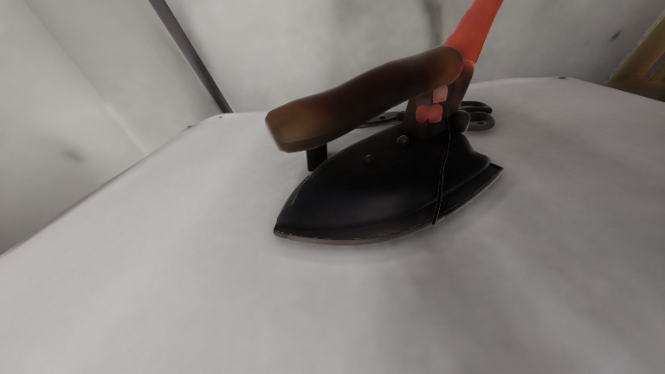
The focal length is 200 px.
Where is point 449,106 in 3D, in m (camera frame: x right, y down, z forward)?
(0.112, -0.078, 0.194)

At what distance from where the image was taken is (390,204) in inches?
6.50

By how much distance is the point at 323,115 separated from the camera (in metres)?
0.126

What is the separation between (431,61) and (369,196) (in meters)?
0.118

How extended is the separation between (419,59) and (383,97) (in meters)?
0.051

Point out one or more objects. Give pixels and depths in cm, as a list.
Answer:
- black steam iron (371, 178): 16.7 cm

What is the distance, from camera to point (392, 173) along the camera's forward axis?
0.170m

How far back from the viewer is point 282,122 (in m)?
0.115

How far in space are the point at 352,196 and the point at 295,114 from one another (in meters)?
0.078

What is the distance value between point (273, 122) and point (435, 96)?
14.7 centimetres

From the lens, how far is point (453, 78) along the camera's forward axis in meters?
0.176

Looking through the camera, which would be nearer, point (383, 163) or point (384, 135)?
point (383, 163)

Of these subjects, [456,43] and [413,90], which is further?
[456,43]

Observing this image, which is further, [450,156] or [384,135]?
[384,135]

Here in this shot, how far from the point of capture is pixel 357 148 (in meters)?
0.201

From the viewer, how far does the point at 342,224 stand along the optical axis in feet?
0.525

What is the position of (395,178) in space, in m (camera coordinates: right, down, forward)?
(0.053, -0.007, 0.170)

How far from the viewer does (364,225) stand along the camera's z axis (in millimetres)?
163
